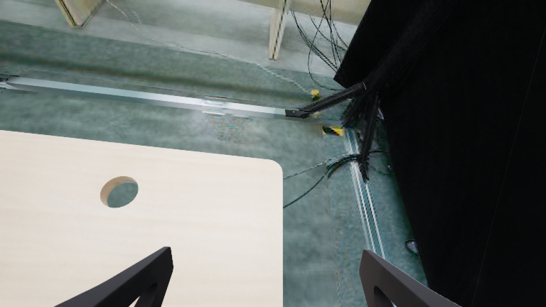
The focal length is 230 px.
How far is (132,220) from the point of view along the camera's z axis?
1.059 ft

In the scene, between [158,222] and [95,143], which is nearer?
[158,222]

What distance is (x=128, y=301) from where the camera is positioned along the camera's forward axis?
2.99 inches

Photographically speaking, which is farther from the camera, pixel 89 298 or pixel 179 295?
pixel 179 295

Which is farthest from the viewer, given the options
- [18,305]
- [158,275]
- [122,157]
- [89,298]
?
[122,157]

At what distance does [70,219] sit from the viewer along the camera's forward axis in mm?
310

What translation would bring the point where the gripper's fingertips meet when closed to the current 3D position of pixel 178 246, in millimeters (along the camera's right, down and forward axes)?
(-129, 80, 210)

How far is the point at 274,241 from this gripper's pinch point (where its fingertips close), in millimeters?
251

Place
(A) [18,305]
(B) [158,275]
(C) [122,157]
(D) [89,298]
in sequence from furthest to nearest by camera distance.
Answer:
1. (C) [122,157]
2. (A) [18,305]
3. (B) [158,275]
4. (D) [89,298]

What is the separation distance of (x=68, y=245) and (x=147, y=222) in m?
0.093

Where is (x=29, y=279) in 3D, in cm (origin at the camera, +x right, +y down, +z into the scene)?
(-29.0, 15.0, 27.0)

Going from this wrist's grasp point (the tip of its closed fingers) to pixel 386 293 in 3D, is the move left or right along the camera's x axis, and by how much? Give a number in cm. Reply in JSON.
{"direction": "right", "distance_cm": 4.5}

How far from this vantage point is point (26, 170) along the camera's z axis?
0.330 meters

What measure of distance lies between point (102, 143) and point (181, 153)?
0.126 metres

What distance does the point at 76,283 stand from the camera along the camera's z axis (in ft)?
0.907

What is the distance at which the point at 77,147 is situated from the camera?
0.361 meters

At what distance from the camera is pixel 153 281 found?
9.1cm

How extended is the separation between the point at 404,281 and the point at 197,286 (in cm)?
29.5

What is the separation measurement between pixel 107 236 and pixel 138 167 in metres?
0.106

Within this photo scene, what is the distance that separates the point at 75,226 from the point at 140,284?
31.8cm

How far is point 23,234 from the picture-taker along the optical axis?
291 millimetres

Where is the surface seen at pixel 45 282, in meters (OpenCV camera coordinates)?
(-0.273, 0.155, 0.272)

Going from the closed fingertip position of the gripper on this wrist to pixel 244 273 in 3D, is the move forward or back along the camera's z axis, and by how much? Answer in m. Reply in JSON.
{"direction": "forward", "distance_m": 0.208}

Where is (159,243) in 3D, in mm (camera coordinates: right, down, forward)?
(-157, 125, 315)

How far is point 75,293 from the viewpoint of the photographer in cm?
27.2

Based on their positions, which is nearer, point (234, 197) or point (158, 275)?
point (158, 275)

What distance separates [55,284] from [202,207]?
0.186m
